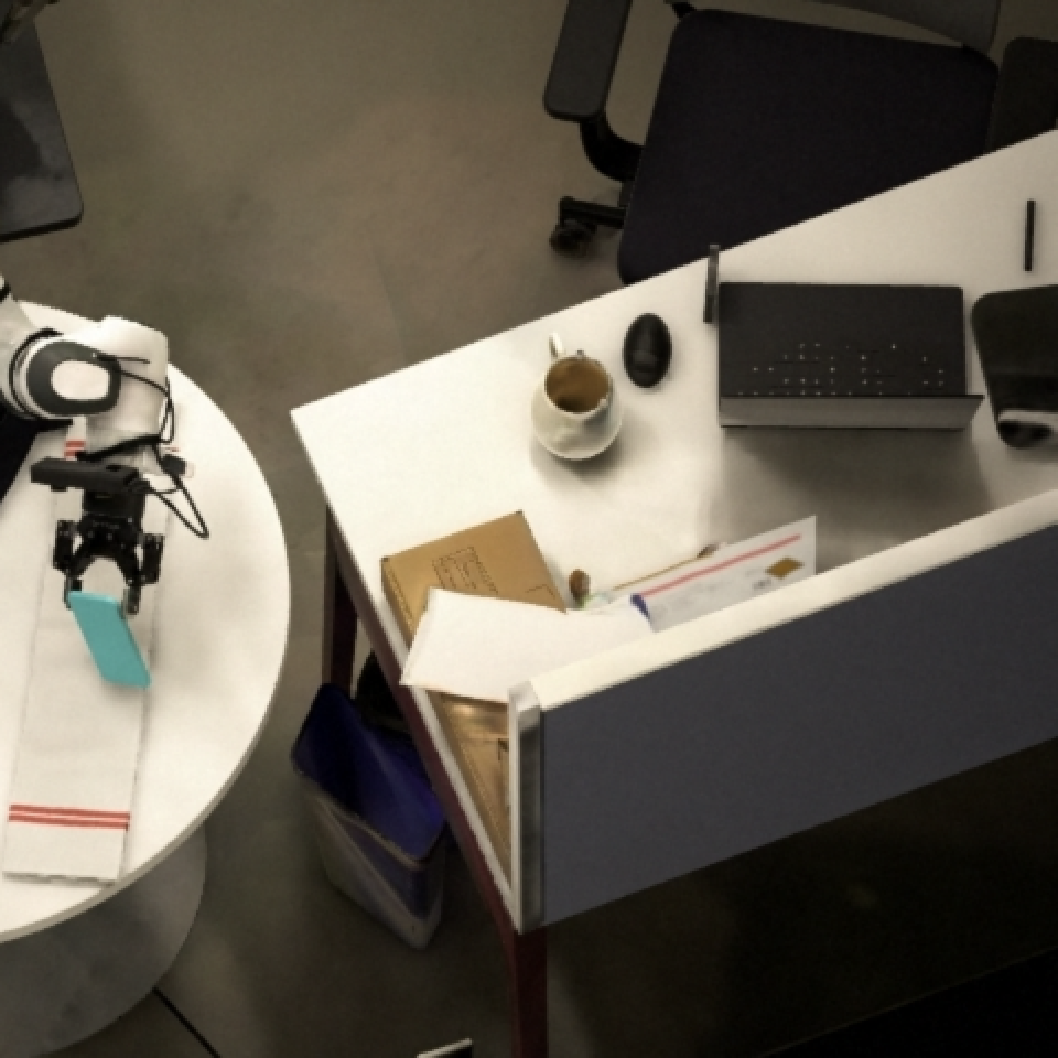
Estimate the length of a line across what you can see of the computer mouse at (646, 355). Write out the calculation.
Physical size ≈ 9.6 cm
Endpoints: (646, 312), (646, 387)
Size in pixels = 387 - 312 = 75 px
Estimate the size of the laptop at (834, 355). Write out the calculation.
Physical size ≈ 30.2 cm
Endpoints: (718, 354), (964, 358)
Size in pixels = √((964 - 718)² + (358 - 354)²) = 246 px
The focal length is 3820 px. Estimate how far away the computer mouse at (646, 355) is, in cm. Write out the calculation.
Depth = focal length · physical size / size in pixels = 3820 · 9.6 / 75 = 489.0 cm
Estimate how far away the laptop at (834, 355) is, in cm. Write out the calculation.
Depth = focal length · physical size / size in pixels = 3820 · 30.2 / 246 = 469.0 cm
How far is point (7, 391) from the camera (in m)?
4.507
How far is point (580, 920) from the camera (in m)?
5.207
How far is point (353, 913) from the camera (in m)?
5.238
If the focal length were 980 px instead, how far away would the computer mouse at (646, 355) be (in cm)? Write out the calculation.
Depth = focal length · physical size / size in pixels = 980 · 9.6 / 75 = 125.4 cm
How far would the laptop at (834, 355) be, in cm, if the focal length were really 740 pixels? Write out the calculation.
Depth = focal length · physical size / size in pixels = 740 · 30.2 / 246 = 90.8 cm
